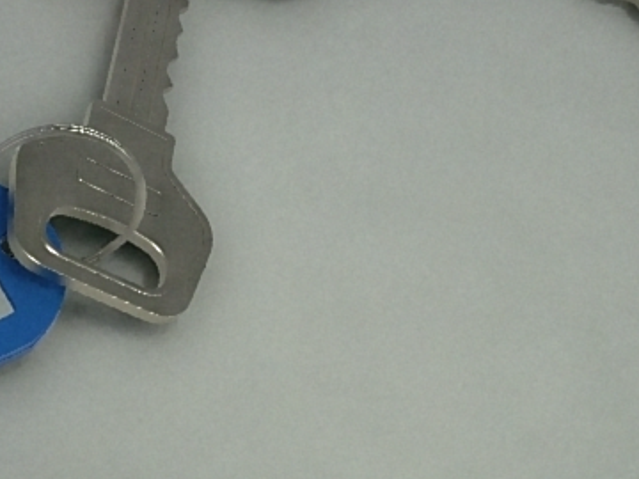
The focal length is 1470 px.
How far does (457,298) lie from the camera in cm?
18.2

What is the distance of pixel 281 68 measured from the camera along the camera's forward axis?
0.19 meters

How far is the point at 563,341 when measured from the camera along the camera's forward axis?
0.601 ft

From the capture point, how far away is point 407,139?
194 mm

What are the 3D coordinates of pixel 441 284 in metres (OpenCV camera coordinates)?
(0.015, 0.006, 0.182)

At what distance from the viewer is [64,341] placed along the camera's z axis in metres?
0.16

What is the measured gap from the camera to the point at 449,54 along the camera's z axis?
20.4 centimetres

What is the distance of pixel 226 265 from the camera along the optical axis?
175 millimetres

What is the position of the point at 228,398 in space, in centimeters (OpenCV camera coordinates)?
(-1.0, 1.8, 16.5)

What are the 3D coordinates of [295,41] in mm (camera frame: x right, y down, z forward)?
(-3, -26, 197)

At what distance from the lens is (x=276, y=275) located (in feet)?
0.58

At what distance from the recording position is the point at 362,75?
0.20 m
